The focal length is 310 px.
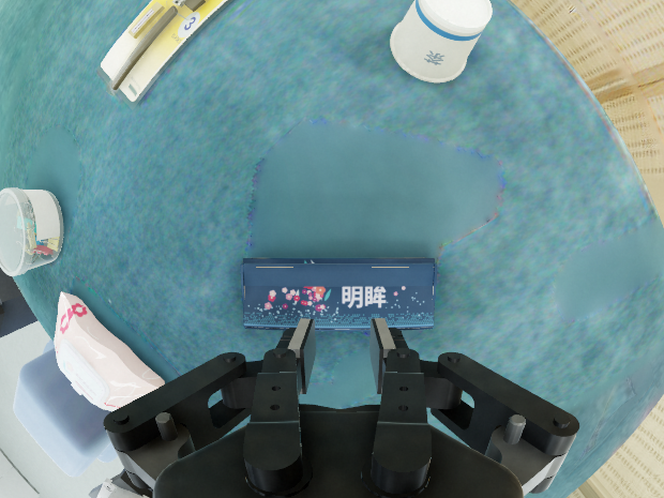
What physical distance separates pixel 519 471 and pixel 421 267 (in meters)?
0.184

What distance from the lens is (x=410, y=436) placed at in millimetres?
55

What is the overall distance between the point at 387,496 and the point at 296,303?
19.2 cm

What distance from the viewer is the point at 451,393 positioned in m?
0.097

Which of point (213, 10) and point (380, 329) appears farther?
point (213, 10)

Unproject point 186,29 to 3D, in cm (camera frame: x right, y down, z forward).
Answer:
(-14.4, -21.8, 22.6)

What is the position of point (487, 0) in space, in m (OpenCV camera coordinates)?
(0.110, -0.176, 0.147)

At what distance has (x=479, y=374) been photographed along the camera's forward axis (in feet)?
0.290

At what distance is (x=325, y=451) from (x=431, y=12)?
0.770ft

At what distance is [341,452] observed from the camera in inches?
2.40

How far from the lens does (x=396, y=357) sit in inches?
4.17

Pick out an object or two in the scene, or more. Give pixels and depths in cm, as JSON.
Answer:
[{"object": "white paper cup", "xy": [446, 17], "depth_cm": 15.5}, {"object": "clear plastic tub", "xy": [47, 224], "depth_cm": 23.3}, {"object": "glasses case", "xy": [316, 280], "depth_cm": 23.3}, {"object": "razor", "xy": [134, 68], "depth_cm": 22.7}]

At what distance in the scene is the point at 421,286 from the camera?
0.232 m

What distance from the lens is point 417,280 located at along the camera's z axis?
9.09 inches

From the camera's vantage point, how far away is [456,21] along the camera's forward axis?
0.155 metres

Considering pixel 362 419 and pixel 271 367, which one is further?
pixel 271 367

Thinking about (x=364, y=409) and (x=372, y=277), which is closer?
(x=364, y=409)

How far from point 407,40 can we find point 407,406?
0.813 feet
